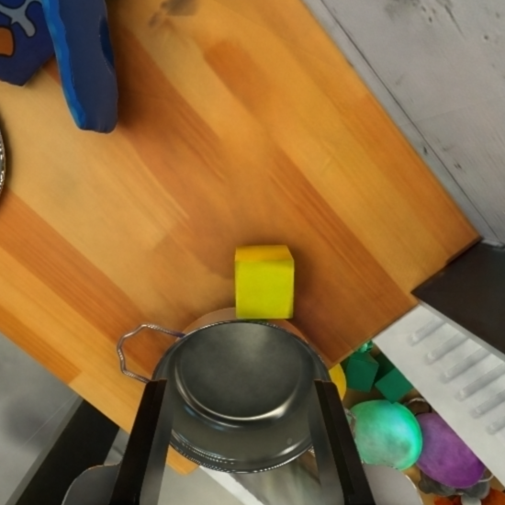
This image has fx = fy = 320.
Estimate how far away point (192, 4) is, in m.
0.147
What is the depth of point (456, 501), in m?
0.341
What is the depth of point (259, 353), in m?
0.196
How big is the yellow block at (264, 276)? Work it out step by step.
Actual size ~ 4.0 cm
Edges: (264, 245), (264, 318)
Size in pixels = 318 - 245 = 73 px
